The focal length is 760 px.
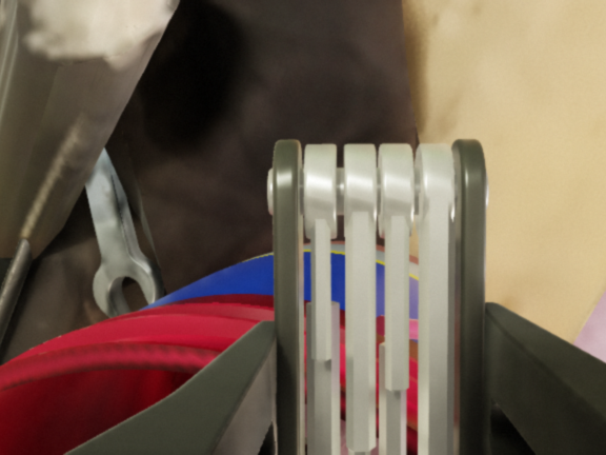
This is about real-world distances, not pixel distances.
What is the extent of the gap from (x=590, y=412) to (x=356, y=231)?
0.144 feet

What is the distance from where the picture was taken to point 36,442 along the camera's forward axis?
259 mm

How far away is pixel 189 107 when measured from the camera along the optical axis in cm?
29.8

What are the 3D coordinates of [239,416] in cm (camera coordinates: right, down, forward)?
(-0.6, 1.8, 7.1)

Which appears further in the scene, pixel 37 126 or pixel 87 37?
pixel 37 126

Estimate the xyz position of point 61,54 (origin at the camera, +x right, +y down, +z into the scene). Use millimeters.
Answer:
(-76, -54, 245)

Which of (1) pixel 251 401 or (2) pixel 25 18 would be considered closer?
(1) pixel 251 401

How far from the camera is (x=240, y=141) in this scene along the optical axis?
0.303 meters

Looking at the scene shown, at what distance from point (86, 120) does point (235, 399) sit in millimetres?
218

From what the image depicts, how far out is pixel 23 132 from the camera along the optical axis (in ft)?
0.935

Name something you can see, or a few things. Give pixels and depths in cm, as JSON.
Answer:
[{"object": "thin metal rod", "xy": [4, 307], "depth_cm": 37.5}, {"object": "grey-brown slab", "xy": [72, 98], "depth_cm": 26.1}, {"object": "spanner", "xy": [135, 263], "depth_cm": 35.9}]

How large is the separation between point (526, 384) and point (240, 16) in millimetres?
201

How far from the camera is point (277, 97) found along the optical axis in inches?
10.85

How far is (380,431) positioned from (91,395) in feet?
0.649

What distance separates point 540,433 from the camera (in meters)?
0.073

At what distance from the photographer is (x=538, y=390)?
0.240ft

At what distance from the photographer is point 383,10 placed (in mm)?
263

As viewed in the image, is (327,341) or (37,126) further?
(37,126)
